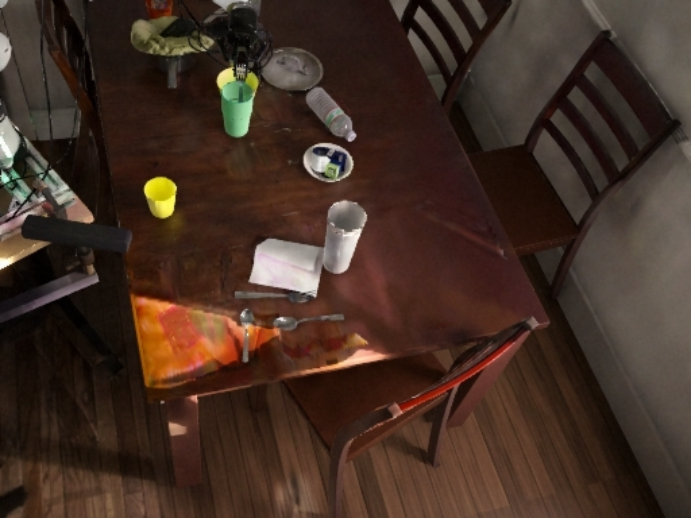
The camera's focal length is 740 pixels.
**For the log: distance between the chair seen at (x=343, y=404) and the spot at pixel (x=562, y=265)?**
107 cm

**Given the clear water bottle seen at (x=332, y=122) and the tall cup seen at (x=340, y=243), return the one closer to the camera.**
the tall cup

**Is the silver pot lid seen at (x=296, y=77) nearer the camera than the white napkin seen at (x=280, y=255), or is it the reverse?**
the white napkin

